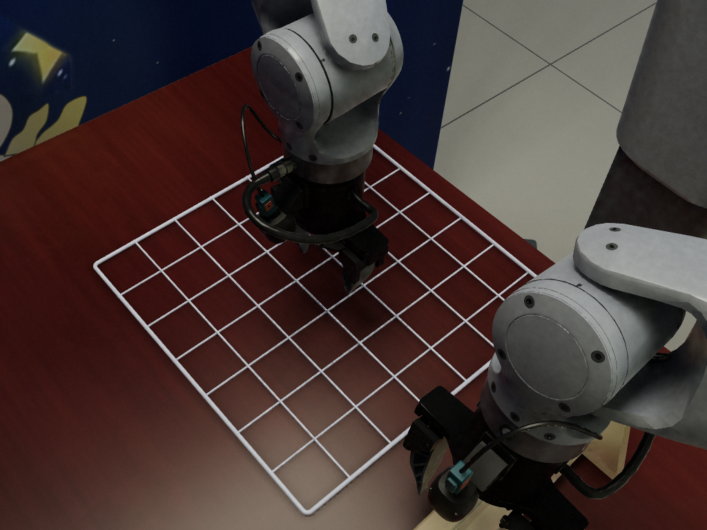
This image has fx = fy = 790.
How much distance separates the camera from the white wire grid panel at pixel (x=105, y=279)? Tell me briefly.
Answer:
Depth: 0.81 m.
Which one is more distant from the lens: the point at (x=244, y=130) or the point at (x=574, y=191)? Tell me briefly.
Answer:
It's the point at (x=574, y=191).
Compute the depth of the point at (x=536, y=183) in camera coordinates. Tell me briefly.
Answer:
Roughly 1.96 m from the viewpoint.
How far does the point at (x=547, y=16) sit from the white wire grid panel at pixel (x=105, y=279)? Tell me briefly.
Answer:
Roughly 1.94 m in a straight line.
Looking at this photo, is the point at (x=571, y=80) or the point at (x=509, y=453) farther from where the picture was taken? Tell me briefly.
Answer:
That would be the point at (x=571, y=80).
